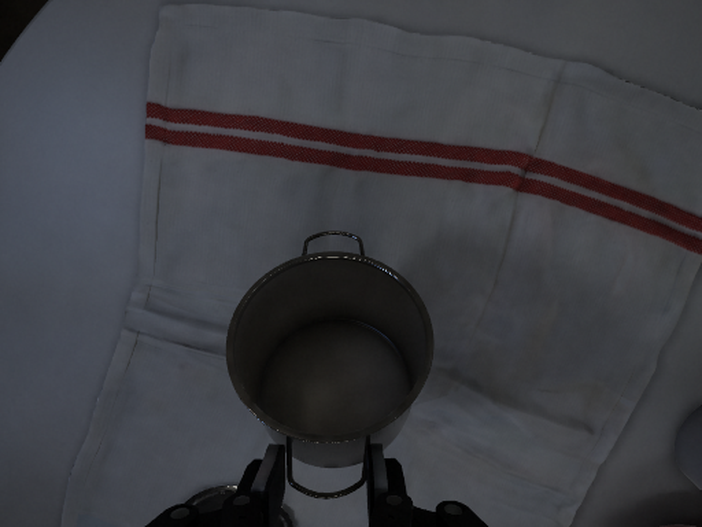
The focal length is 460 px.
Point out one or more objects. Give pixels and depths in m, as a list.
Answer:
- steel pot (325, 312): 0.288 m

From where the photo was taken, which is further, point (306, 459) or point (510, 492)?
point (510, 492)

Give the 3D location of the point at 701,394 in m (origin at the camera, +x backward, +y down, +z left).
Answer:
(-0.357, 0.101, -0.270)

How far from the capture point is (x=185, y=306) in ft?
1.088

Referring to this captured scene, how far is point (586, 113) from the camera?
0.995 feet

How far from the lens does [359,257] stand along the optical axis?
24.0 centimetres

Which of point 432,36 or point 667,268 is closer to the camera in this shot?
point 432,36

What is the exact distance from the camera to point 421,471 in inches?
14.52

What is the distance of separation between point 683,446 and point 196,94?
1.433 feet

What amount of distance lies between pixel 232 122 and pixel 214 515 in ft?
0.759

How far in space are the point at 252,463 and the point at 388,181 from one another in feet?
0.643

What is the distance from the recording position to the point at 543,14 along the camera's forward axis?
0.290 metres

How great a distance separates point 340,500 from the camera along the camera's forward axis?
374 millimetres

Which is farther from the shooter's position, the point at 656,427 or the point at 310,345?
the point at 656,427

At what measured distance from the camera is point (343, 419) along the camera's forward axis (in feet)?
0.847

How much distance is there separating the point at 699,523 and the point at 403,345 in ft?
1.089

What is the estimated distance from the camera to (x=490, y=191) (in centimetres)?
31.4

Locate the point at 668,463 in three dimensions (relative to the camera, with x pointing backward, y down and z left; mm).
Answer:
(-371, 160, -255)
